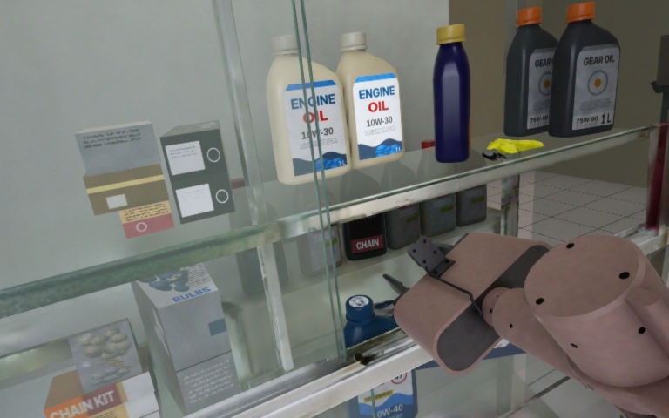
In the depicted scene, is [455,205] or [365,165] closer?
[365,165]

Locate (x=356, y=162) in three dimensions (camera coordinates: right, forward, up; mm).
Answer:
(39, 695, 82)

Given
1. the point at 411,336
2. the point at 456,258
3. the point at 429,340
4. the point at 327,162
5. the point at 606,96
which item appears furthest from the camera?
the point at 606,96

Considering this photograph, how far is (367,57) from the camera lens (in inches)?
26.08

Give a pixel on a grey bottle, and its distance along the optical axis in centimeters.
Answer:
(596, 74), 72.1 centimeters

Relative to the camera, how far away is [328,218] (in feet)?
1.386

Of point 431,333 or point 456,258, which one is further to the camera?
point 456,258

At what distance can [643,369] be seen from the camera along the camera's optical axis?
18.7cm

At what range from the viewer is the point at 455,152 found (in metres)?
0.650

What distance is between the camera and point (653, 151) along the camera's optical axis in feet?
2.293

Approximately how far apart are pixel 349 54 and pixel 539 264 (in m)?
0.527

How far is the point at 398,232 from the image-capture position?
3.419ft

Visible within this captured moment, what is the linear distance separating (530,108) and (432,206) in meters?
0.371

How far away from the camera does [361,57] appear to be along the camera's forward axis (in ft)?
2.161

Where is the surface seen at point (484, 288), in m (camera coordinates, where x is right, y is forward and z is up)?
(0.136, 0.355, -0.072)

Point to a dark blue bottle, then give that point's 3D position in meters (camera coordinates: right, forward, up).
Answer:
(446, 128), at (0.183, 0.642, 0.131)

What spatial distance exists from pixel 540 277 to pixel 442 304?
165 mm

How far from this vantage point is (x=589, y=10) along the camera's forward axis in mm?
693

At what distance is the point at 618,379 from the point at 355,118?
544 millimetres
